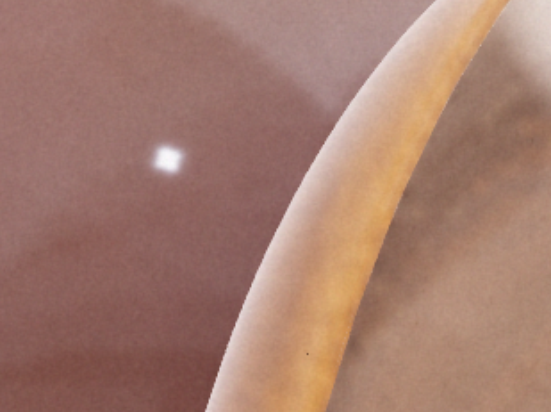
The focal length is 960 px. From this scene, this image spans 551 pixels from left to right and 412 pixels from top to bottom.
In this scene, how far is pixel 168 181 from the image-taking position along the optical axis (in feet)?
0.565

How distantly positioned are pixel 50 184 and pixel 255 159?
4.5 cm

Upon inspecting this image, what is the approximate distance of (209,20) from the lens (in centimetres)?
17.8

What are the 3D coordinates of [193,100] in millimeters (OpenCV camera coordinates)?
(-15, -19, 175)

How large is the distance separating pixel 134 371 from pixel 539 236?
7.2 cm

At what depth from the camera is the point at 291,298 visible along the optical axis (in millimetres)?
73

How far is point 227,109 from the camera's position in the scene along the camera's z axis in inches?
7.12

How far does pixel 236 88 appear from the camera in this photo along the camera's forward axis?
0.182 metres

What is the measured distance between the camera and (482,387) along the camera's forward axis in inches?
5.18

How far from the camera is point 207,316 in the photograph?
0.587 ft

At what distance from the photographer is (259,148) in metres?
0.186

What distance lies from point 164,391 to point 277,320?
105mm

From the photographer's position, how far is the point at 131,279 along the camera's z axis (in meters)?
0.167

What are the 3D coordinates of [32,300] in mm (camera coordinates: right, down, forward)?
(-40, 16, 155)

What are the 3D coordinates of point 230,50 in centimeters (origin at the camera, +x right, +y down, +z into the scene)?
(-0.8, -2.9, 18.1)

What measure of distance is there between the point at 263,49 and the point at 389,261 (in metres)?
0.082
